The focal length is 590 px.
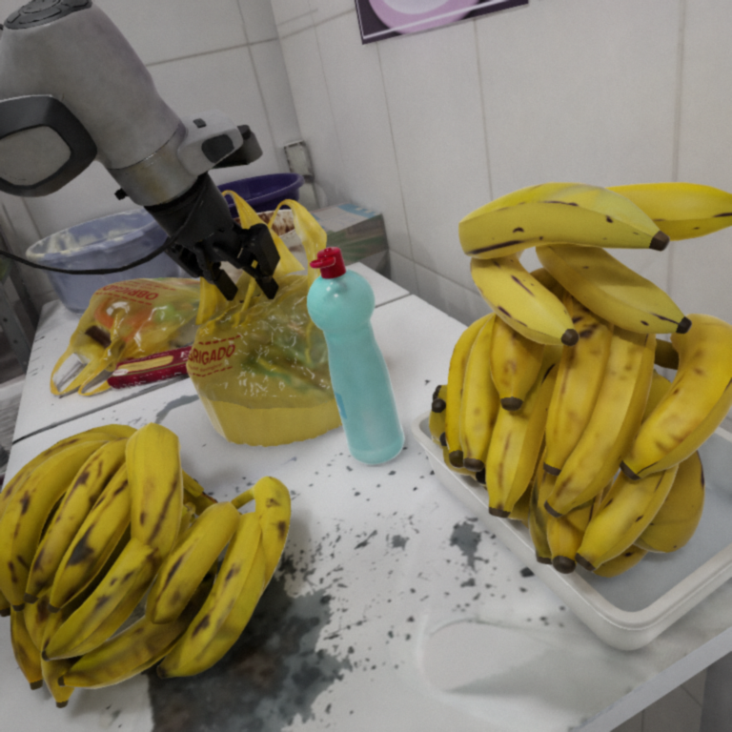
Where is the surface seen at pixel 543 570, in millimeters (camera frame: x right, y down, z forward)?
(133, 153, 446)

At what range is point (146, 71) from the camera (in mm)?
537

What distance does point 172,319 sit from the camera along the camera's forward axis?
1002mm

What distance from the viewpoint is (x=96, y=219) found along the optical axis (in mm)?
1401

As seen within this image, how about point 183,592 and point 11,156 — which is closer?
point 183,592

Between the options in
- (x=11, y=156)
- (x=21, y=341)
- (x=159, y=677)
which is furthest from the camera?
(x=21, y=341)

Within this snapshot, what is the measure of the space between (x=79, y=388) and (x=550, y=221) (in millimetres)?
836

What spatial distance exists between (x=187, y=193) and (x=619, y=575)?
20.76 inches

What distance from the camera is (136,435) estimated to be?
0.494m

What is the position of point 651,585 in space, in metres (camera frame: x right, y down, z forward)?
(0.212, 0.163, 0.441)

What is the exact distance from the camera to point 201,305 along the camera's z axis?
778mm

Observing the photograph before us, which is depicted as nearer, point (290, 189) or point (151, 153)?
point (151, 153)

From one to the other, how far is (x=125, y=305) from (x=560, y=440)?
33.41 inches

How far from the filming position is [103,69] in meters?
0.498

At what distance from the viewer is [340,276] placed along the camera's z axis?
1.794ft

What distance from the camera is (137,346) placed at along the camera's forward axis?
971mm

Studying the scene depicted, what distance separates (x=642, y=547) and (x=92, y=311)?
3.083 feet
